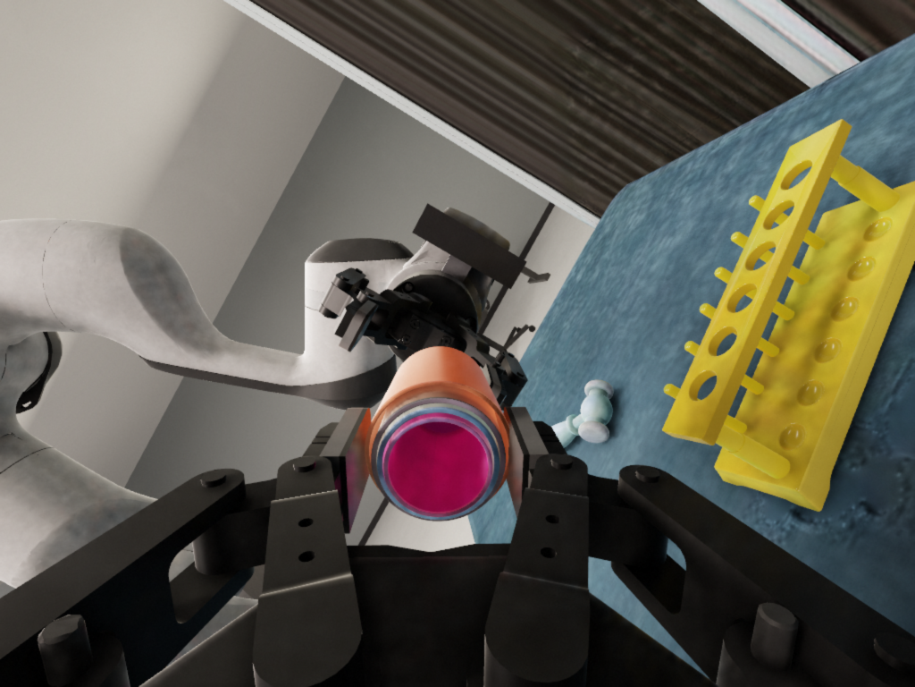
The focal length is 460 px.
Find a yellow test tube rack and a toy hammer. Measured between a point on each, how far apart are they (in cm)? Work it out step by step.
Yellow test tube rack: at (854, 245), depth ≈ 32.8 cm
Toy hammer: at (565, 430), depth ≈ 58.6 cm
Gap in the image plane ≈ 23.3 cm
Depth gap = 58.6 − 32.8 = 25.8 cm
Distance = √(gap in the image plane² + depth gap²) = √(23.3² + 25.8²) = 34.8 cm
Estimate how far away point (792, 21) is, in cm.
51.1
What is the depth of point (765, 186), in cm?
49.6
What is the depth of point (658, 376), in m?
0.499
